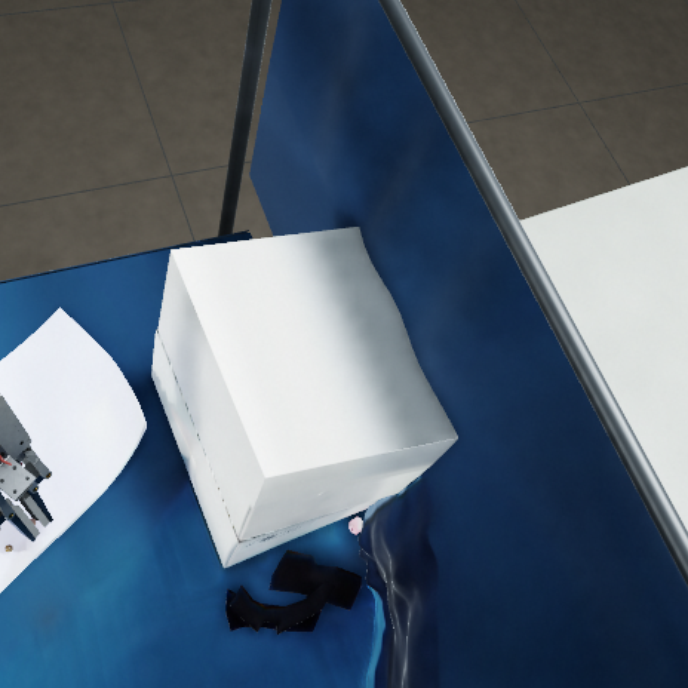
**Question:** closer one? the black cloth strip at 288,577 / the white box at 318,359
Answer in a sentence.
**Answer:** That's the white box.

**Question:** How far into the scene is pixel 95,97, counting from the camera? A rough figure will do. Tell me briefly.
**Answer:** 216 centimeters, roughly.

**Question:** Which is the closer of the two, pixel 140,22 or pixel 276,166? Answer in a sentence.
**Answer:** It looks like pixel 276,166 is nearer.

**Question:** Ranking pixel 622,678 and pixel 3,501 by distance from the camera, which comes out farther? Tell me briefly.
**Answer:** pixel 3,501

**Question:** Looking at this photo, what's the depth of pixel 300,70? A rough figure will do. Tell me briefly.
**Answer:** Looks like 97 centimeters.

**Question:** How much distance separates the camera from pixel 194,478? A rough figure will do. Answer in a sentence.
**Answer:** Pixel 194,478 sits about 99 centimeters away.

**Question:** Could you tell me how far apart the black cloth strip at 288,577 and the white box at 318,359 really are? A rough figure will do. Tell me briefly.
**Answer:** Around 29 centimeters.

